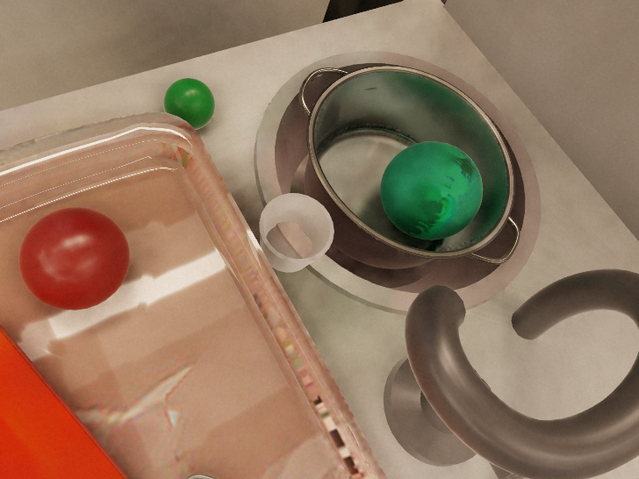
The camera sees the toy tomato at pixel (71, 250) at a depth of 17.5cm.
The camera sees the green ball at pixel (433, 186) at a depth of 27.7cm.
The camera sees the spot at (6, 374) at a depth of 17.8cm.
